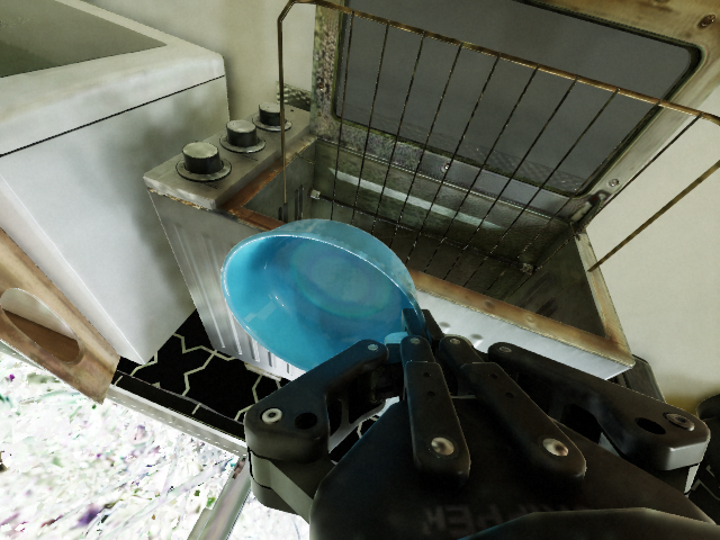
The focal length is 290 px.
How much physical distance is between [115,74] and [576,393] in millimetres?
411

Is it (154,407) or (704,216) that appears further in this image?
(154,407)

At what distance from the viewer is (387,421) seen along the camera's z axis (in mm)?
82

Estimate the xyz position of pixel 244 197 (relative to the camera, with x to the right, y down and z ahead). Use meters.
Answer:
(-0.104, -0.065, 0.263)

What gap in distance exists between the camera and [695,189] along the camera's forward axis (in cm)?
34.3

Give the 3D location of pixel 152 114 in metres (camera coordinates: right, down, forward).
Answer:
(-0.226, -0.170, 0.318)

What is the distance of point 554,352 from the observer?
0.231m

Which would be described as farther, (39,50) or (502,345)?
(39,50)

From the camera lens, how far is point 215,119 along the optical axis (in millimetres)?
413

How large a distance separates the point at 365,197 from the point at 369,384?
32.9 centimetres

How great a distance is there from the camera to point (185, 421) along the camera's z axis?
1.837 feet

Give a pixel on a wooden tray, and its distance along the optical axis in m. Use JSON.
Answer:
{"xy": [23, 298], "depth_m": 0.399}

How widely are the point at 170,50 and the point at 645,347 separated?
0.847 meters

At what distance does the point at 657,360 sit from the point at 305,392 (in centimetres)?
72.6

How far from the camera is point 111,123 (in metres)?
0.282

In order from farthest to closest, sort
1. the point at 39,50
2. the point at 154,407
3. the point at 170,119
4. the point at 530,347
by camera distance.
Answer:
the point at 154,407
the point at 170,119
the point at 39,50
the point at 530,347

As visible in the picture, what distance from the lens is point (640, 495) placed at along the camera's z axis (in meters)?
0.062

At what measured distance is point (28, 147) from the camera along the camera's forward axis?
23.0cm
